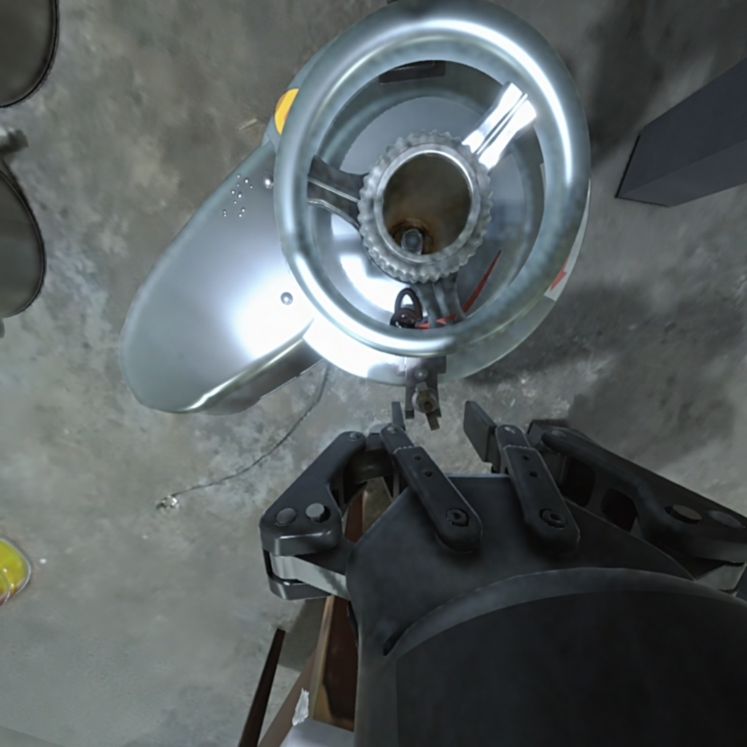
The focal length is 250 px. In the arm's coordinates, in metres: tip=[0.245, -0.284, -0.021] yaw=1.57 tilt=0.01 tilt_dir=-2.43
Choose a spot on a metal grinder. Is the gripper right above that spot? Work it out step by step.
Metal grinder: pixel (349, 125)
Where the gripper would land: (430, 409)
Gap right in the picture ≈ -0.052 m
Gap up in the picture ≈ 0.173 m
Picture right, in the arm's axes = (cos(yaw), sin(yaw)) = (cos(1.57), sin(1.57)) = (0.001, 1.000)
Picture up, in the arm's axes = (-sin(yaw), cos(yaw)) = (-1.000, 0.001)
Move = gap right × picture right + gap up × picture up = -0.052 × (0.001, 1.000) + 0.173 × (-1.000, 0.001) = (-0.173, -0.052) m
Goal = tip + move = (0.245, -0.284) + (-0.173, -0.052) = (0.072, -0.336) m
Distance to move = √((-0.173)² + (-0.052)²) = 0.181 m
Lined up (within 0.02 m)? 0.181 ≥ 0.02, so no
